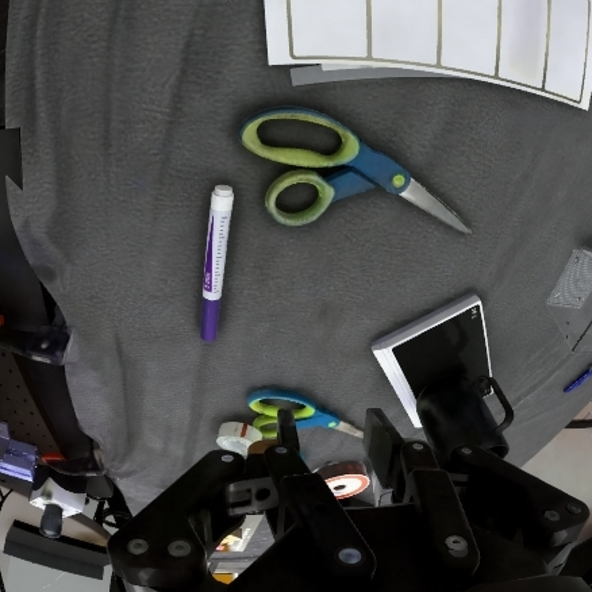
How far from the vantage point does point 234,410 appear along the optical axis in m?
0.397

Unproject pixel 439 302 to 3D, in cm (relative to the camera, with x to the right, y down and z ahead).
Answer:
(14.3, 0.4, 34.4)

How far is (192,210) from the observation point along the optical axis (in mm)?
253

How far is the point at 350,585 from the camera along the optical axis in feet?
0.182

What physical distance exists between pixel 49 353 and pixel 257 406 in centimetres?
22.1

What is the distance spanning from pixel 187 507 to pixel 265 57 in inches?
9.38

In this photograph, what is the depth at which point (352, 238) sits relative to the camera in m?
0.288

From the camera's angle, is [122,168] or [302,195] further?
[302,195]

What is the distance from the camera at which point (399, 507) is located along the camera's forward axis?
87 millimetres

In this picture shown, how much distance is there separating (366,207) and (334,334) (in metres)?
0.132

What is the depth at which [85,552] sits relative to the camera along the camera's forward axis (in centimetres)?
74.0

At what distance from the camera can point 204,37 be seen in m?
0.183

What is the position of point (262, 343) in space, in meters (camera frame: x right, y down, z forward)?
(-0.031, 0.045, 0.341)

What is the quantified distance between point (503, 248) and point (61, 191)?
0.381 metres

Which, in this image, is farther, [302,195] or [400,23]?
[302,195]

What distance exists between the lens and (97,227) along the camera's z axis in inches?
9.58

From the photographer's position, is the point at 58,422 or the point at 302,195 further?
the point at 58,422

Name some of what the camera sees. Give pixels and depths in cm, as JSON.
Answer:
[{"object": "empty clear container", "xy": [583, 300], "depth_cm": 30.0}, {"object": "purple marker", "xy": [216, 233], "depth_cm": 25.1}]
